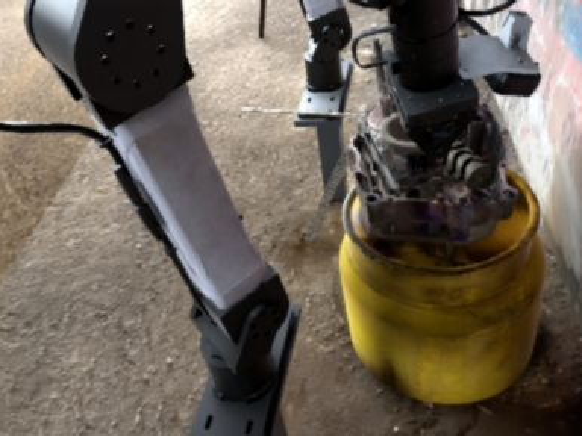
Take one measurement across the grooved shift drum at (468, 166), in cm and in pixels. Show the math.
Physical size ≈ 3.6 cm
Opposite edges: (457, 179), (478, 156)
Apparent size = √((478 − 457)² + (179 − 156)²) = 31 px
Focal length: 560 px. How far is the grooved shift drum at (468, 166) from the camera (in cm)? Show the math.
Depth = focal length × physical size / apparent size = 560 × 3.6 / 31 = 65.0 cm
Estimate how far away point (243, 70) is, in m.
1.676
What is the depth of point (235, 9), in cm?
206.5
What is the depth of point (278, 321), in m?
0.492
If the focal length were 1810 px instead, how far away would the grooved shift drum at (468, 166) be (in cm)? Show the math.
Depth = focal length × physical size / apparent size = 1810 × 3.6 / 31 = 210.2 cm
